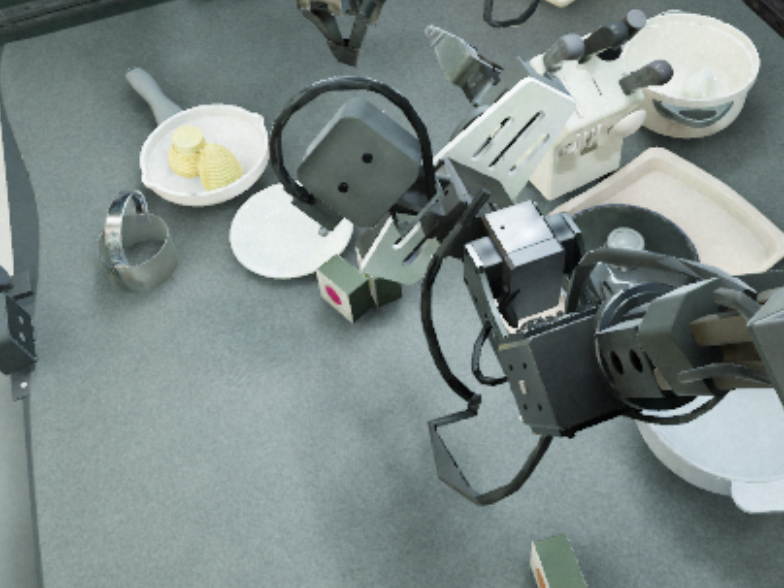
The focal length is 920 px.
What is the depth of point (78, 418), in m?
0.667
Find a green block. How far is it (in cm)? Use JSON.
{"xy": [550, 559], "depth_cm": 53.8}
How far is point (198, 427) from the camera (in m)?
0.654
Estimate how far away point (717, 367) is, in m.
0.238
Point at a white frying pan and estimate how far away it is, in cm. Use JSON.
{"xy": [220, 125], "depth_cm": 84.6}
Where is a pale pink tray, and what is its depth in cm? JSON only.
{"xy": [689, 200], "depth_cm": 75.9}
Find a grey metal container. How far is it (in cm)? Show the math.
Location: (162, 272)
Endpoints: (101, 258), (166, 225)
Size in pixels = sqrt((166 - 101)^2 + (258 - 225)^2) = 73 px
Real size: about 5.7 cm
Depth = focal length * real size / size in pixels = 920 * 5.7 / 73 = 71.8 cm
